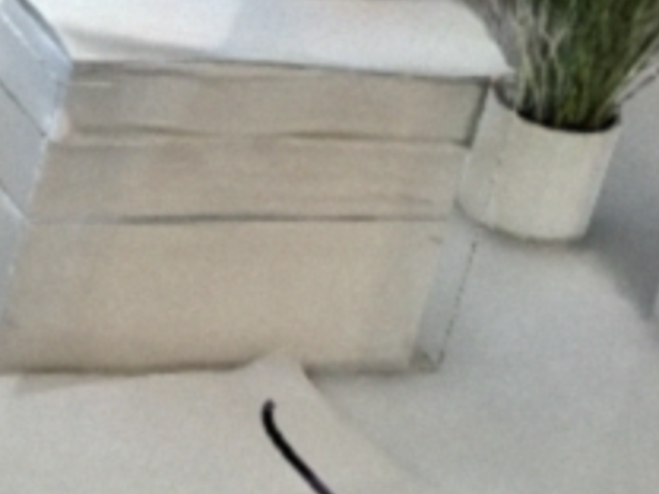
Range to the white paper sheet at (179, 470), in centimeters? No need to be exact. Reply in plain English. It's roughly 325 cm from the lens.
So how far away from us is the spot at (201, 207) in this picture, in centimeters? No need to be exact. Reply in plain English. The depth is 331 cm.
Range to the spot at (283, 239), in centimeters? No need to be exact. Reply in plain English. I'd estimate 333 cm.
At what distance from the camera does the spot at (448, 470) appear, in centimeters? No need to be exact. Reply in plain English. About 333 cm.
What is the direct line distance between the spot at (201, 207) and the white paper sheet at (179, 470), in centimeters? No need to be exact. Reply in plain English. Somewhere around 14 cm.
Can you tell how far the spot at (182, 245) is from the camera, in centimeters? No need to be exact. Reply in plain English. Approximately 331 cm.
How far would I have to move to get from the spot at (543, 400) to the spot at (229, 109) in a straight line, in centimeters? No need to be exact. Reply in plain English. Best guess: 26 cm.
